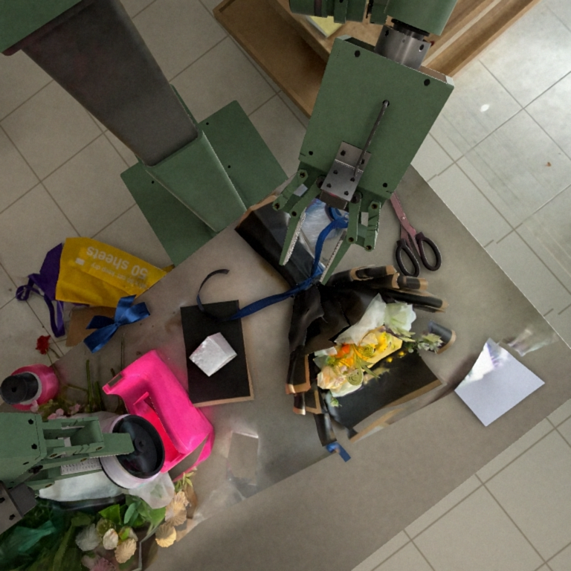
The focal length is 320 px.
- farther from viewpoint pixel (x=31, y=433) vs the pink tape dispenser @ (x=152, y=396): the pink tape dispenser @ (x=152, y=396)
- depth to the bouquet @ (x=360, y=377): 47 cm
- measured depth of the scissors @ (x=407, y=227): 57 cm
